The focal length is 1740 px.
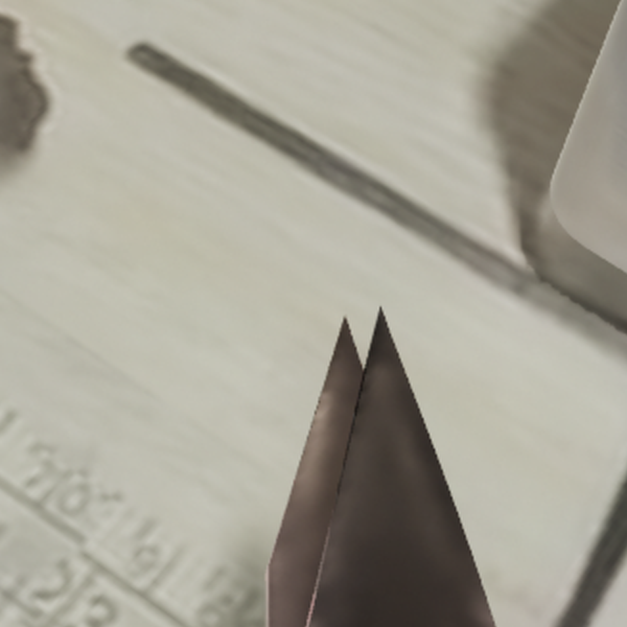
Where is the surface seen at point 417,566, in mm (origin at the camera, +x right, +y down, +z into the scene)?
(7, 17, 119)

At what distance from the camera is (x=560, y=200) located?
8.38 inches

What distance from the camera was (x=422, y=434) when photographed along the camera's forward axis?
0.410 ft

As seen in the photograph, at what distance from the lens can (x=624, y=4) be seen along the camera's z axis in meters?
0.190

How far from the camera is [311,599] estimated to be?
11.8 centimetres

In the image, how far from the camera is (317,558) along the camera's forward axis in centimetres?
12.0

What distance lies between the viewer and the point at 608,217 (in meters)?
0.207

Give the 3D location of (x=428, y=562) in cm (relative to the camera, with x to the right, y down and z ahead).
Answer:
(0.8, 1.7, 11.9)

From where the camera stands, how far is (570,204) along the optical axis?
21.1cm

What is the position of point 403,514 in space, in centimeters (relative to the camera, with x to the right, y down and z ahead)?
(0.6, 1.4, 12.1)

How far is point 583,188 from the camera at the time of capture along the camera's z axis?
207 mm

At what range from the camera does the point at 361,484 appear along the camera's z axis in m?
0.122
